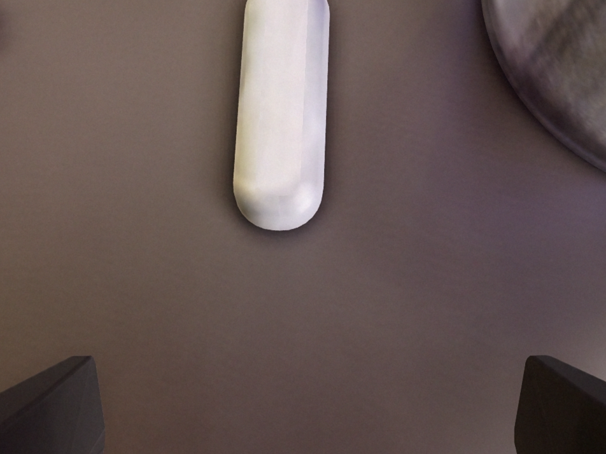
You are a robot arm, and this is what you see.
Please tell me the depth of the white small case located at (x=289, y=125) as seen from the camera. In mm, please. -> It's about 170 millimeters away.
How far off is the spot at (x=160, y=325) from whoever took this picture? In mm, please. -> Close to 175 millimeters.
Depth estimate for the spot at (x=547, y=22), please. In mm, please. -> Close to 164 millimeters.
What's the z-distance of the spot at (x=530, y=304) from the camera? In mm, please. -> Depth: 179 millimeters.
